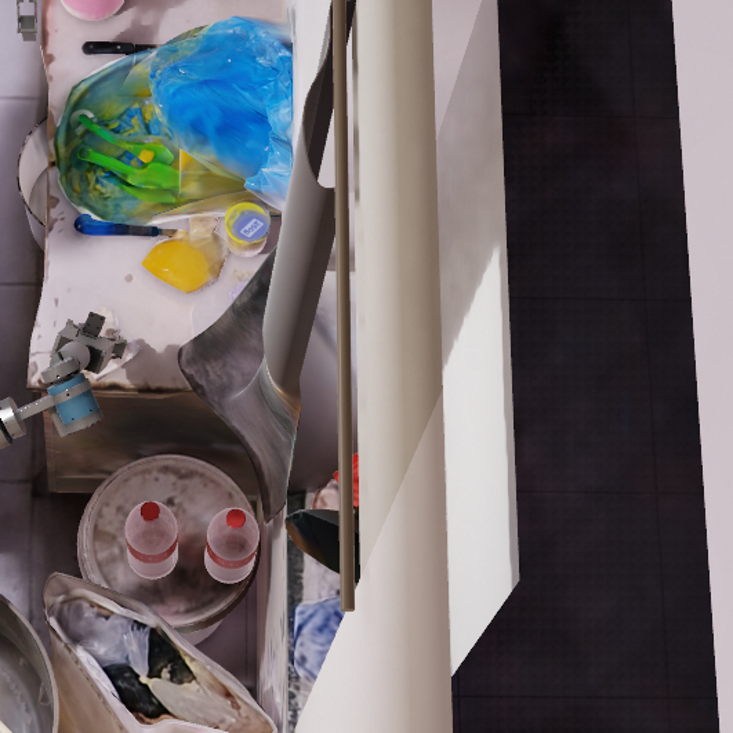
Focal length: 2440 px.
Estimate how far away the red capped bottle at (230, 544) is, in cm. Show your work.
True span ≈ 8.7 cm
Edges: (205, 540), (256, 550)
Span in pixels = √((256 − 205)² + (550 − 540)²) = 52 px
Distance = focal length × true span ÷ span in pixels = 2440 × 8.7 ÷ 52 = 408.2 cm
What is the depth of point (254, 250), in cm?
409.7
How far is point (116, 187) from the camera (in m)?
4.14
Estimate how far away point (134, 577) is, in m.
4.27
